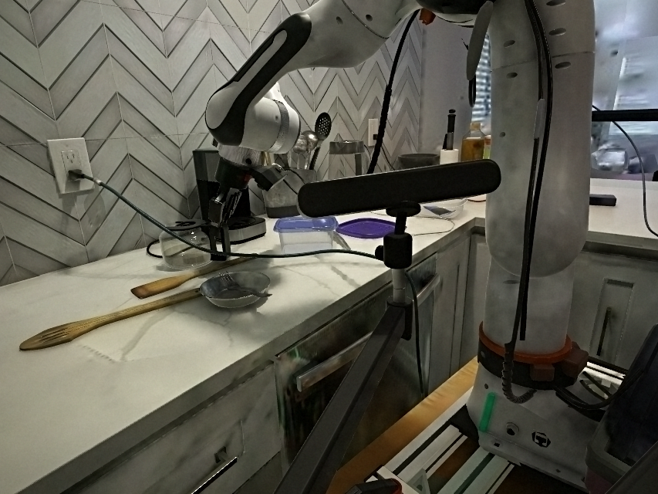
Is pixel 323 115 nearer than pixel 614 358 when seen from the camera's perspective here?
No

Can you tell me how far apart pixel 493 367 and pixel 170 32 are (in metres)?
1.089

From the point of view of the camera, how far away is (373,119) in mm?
1820

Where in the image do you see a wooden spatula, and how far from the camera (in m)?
[177, 282], 0.804 m

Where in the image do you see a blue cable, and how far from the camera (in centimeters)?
(94, 204), 88.2 centimeters

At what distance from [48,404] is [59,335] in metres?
0.176

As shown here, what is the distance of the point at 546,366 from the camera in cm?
53.5

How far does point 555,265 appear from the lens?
43.7cm

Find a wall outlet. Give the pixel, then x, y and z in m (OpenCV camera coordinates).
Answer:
(61, 150), at (-0.609, -0.220, 0.859)

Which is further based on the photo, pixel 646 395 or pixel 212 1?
pixel 212 1

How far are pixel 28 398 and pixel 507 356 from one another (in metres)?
0.572

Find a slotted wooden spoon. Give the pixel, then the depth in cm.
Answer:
(95, 323), 64.4 cm

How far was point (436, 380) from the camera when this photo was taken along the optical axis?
1.266 metres

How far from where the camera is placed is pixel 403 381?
106.1 centimetres

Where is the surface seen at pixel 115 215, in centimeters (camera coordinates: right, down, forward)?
(-55.4, -8.1, 98.3)

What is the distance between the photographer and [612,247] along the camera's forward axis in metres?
1.096

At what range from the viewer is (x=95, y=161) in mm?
924

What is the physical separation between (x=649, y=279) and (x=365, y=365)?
3.683 ft

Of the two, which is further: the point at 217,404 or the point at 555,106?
the point at 217,404

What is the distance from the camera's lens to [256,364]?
58.0 centimetres

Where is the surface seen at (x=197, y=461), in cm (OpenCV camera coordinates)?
(-18.8, 30.5, 54.4)
